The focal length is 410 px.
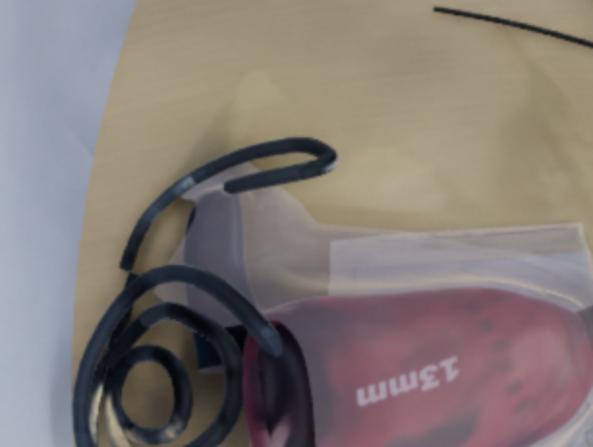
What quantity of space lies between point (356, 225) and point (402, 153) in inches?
1.99

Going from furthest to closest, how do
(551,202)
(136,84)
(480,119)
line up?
(136,84) → (480,119) → (551,202)

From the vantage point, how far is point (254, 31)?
262 millimetres

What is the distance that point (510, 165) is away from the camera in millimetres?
210

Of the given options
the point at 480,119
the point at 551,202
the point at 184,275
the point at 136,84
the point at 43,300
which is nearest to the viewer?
the point at 184,275

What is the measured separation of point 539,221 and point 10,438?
0.916 feet

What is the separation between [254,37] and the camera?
259mm

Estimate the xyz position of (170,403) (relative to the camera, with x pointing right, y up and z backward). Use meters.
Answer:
(-0.061, -0.085, -0.176)

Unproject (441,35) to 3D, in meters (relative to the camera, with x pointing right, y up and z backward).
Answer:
(0.100, 0.132, -0.252)

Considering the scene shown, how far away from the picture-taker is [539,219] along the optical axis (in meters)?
0.197

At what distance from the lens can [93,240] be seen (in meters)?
0.210

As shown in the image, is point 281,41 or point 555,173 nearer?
point 555,173

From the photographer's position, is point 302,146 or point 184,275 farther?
point 302,146

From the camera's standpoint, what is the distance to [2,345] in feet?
0.442

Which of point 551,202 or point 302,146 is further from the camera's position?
point 551,202

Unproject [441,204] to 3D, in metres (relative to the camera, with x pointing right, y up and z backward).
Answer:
(0.076, 0.010, -0.204)

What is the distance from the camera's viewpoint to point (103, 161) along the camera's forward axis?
0.230 meters

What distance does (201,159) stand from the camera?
22.4cm

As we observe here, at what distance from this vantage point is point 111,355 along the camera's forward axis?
15.8cm

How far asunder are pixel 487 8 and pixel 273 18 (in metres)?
0.166

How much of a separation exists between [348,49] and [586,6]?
243mm

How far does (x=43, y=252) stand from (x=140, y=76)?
5.53 inches

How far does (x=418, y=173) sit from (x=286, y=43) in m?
0.126
